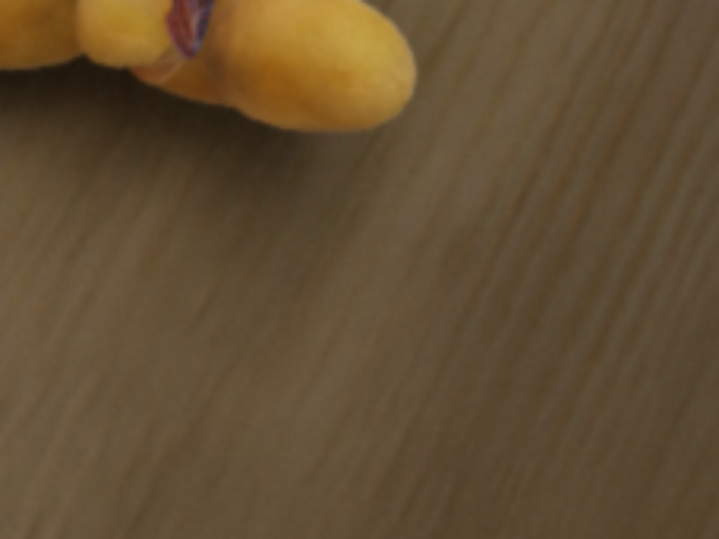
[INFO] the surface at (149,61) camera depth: 10 inches.
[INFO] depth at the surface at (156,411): 11 inches.
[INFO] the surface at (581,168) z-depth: 12 inches.
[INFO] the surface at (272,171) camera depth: 11 inches.
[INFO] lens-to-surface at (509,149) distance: 11 inches.
